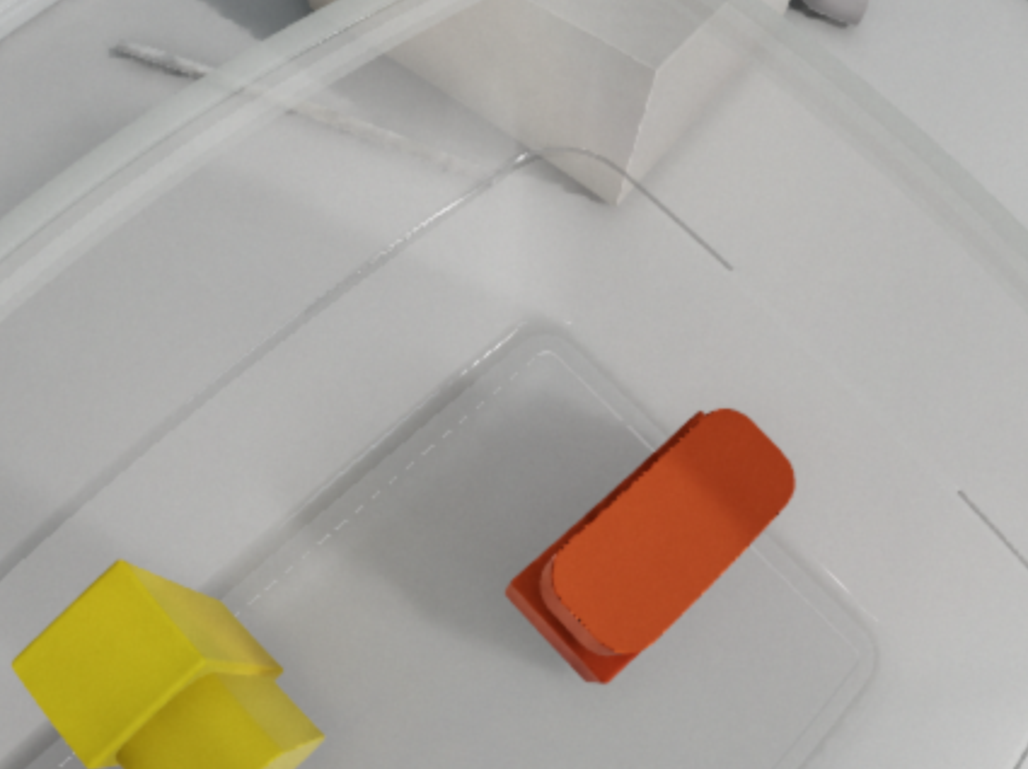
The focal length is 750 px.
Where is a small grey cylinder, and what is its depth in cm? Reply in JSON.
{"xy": [850, 1], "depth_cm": 27.8}
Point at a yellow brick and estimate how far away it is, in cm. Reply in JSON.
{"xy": [182, 683], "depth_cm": 10.9}
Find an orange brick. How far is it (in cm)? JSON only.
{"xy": [651, 528], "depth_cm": 14.9}
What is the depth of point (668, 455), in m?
0.16
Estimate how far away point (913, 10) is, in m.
0.31
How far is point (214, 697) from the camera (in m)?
0.11
